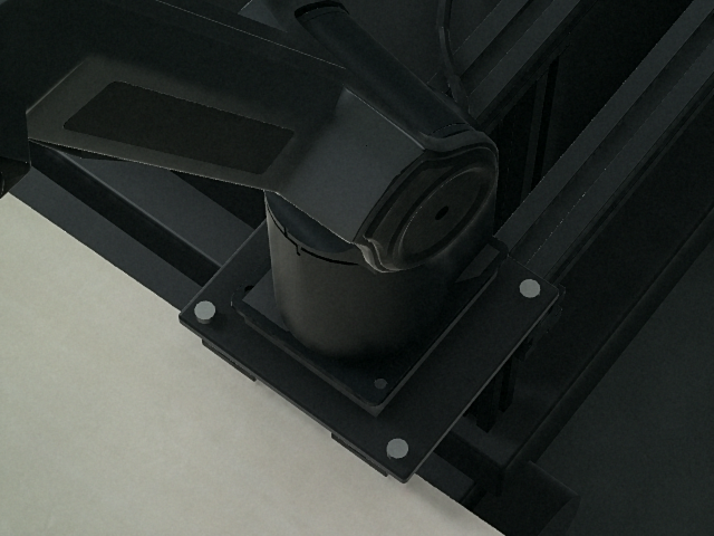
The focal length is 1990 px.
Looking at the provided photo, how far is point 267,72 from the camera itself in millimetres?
622

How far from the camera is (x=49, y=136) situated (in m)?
0.553

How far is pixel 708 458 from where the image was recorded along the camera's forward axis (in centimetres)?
165.0

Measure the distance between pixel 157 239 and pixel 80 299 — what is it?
0.613m

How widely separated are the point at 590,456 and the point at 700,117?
1.023ft

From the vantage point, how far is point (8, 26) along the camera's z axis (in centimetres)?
50.5

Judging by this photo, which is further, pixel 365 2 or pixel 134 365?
pixel 365 2

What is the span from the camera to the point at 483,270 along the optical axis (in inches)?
33.09

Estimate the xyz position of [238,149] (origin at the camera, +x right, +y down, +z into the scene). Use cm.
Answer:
(-3.8, -3.8, 63.4)

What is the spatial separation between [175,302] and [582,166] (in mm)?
649

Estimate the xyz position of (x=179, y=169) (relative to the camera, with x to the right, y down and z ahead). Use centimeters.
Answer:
(-5.5, -3.1, 61.7)

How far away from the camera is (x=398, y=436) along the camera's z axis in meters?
0.829

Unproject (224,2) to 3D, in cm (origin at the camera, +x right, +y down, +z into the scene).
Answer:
(-6.5, -12.9, 97.1)

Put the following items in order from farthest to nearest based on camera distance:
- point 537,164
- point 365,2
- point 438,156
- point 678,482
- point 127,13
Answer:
point 678,482, point 537,164, point 365,2, point 438,156, point 127,13

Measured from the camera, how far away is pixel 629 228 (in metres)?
1.466

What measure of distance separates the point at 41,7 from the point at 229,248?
946 mm

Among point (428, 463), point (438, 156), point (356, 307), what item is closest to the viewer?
point (438, 156)

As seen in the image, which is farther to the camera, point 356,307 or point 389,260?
point 356,307

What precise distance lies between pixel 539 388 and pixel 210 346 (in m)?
0.578

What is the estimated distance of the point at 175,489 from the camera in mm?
838

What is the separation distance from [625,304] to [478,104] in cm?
54.9

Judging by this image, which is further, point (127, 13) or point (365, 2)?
point (365, 2)

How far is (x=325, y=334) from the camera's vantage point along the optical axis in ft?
2.637
